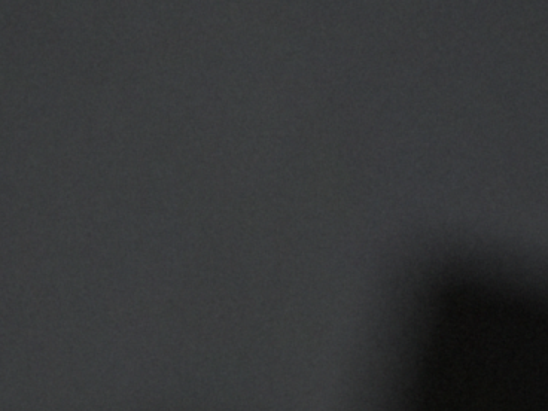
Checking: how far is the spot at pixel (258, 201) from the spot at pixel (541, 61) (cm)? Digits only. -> 6.1
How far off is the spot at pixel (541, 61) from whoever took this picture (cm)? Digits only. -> 26.1
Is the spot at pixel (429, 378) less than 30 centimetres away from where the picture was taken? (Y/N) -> Y
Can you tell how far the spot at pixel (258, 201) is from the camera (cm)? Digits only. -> 24.4
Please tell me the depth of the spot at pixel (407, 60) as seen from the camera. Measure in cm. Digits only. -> 25.9
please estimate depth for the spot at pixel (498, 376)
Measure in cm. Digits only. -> 23.4
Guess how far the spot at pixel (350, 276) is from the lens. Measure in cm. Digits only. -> 23.9
